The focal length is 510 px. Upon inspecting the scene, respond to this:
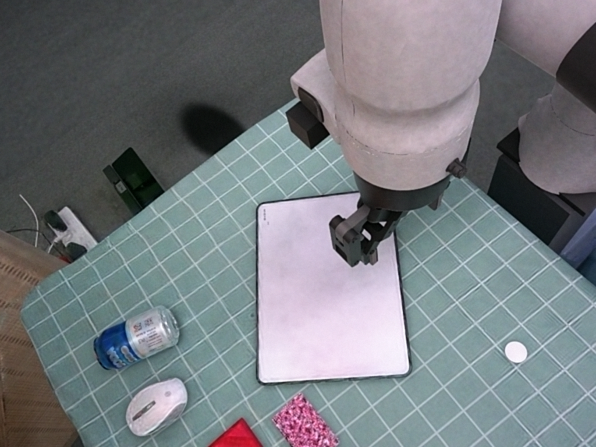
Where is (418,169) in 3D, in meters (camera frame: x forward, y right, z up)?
(0.315, 0.074, 0.034)

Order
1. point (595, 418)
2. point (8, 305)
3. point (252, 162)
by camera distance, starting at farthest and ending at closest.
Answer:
point (8, 305) > point (252, 162) > point (595, 418)

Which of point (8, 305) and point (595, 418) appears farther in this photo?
point (8, 305)

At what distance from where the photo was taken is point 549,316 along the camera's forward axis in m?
0.720

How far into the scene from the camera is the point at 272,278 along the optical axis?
0.815m

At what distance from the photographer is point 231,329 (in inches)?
31.47

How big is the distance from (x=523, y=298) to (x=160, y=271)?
57.0cm

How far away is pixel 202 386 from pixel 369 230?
457 millimetres

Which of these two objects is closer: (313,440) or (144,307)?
(313,440)

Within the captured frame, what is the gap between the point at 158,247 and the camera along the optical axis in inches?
34.73

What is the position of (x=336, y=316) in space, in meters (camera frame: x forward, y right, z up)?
(0.772, 0.057, -0.140)

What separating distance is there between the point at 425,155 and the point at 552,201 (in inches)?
23.02

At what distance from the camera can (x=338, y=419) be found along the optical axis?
2.354ft

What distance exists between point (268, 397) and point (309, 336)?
0.350 feet

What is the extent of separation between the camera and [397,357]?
73.2 centimetres

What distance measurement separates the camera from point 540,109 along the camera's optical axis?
0.745m

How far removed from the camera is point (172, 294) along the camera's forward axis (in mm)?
842
